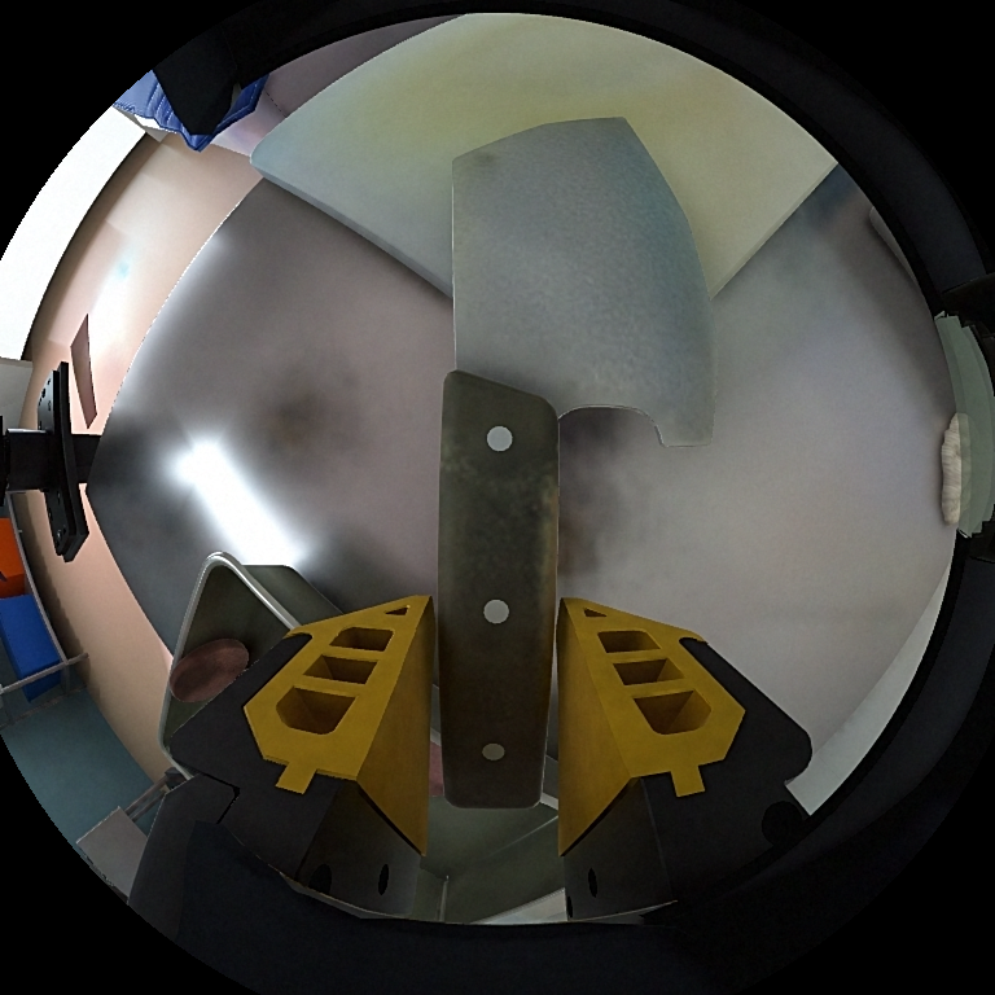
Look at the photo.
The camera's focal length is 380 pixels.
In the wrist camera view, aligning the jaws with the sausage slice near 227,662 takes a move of 158 mm left and 95 mm down.
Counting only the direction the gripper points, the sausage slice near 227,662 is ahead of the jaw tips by 31 mm.
